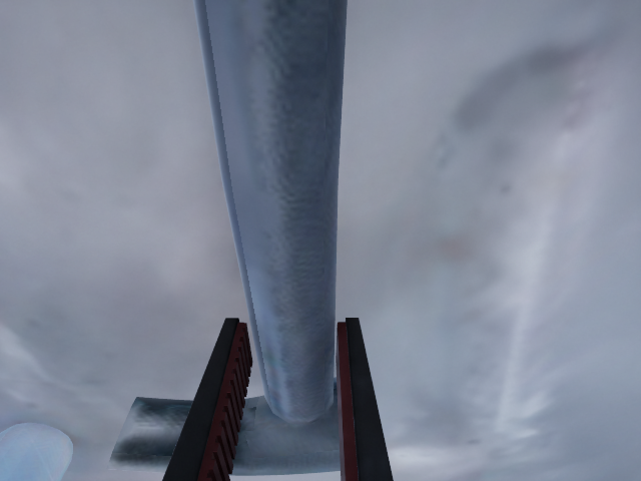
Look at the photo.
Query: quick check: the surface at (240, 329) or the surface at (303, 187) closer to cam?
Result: The surface at (303, 187).
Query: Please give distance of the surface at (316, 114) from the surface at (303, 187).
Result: 18 mm.
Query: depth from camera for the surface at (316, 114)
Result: 84 mm.
